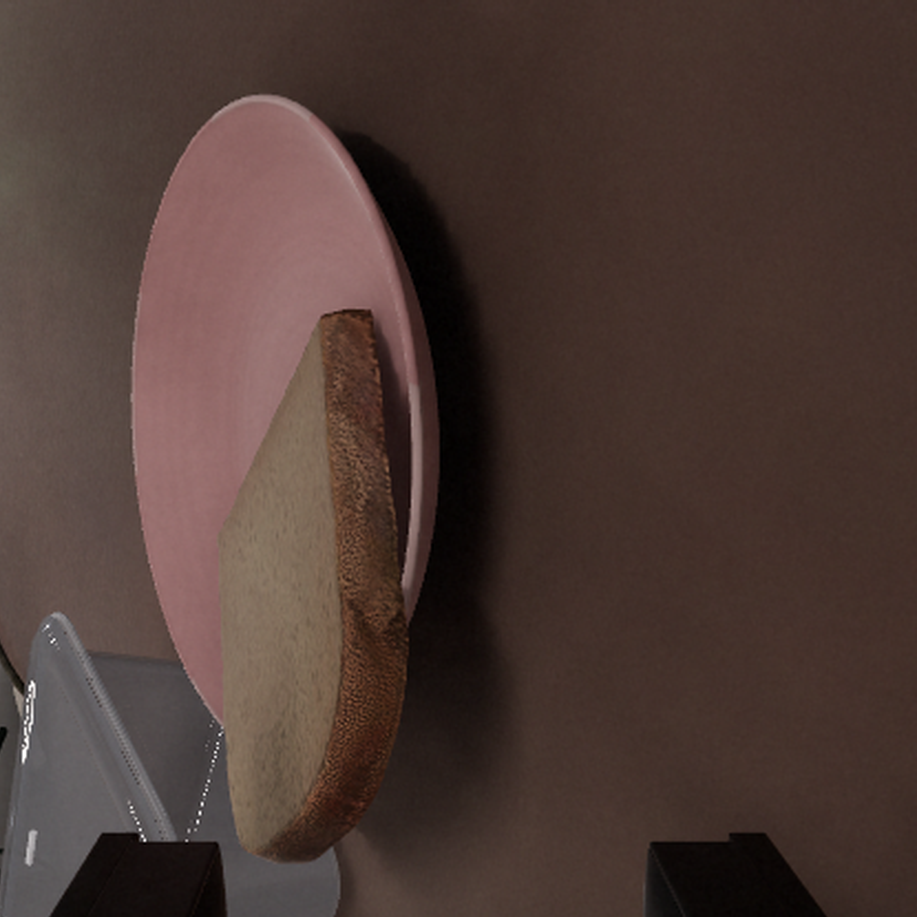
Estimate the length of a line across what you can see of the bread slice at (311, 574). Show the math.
True span ≈ 14.5 cm
Opposite edges: (304, 351), (322, 855)
Apparent span = √((322 − 304)² + (855 − 351)²) = 504 px
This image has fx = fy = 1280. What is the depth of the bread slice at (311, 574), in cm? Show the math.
Depth = focal length × true span ÷ apparent span = 1280 × 14.5 ÷ 504 = 36.8 cm
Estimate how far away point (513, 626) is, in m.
0.33
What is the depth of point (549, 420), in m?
0.31
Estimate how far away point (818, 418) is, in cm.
24.3
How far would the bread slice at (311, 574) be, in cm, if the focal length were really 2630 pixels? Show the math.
Depth = focal length × true span ÷ apparent span = 2630 × 14.5 ÷ 504 = 75.7 cm
